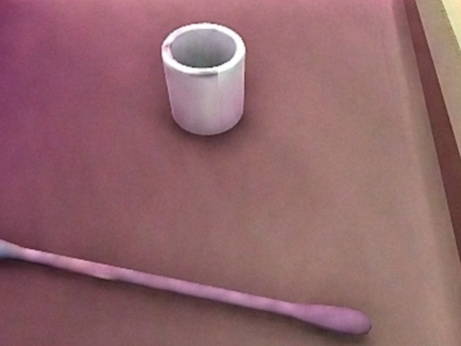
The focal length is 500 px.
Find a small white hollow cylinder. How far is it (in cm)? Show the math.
Pixel: (207, 108)
Edges: (203, 24), (203, 135)
Apparent size = 135 - 24 = 111 px
True size ≈ 2.3 cm
Distance from the camera = focal length * true size / apparent size = 500 * 2.3 / 111 = 10.4 cm
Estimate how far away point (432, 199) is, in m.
0.10
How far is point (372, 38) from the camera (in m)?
0.14
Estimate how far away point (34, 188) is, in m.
0.10
